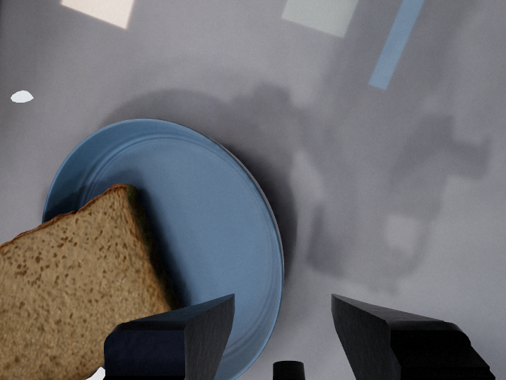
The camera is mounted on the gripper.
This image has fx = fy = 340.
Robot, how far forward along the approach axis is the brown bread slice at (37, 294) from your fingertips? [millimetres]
roughly 56 mm
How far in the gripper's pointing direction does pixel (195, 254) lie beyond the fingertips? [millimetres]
roughly 75 mm
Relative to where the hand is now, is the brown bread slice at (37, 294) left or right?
left
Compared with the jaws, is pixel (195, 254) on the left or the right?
left
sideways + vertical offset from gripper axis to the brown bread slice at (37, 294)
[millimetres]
left: 185 mm, down: 26 mm
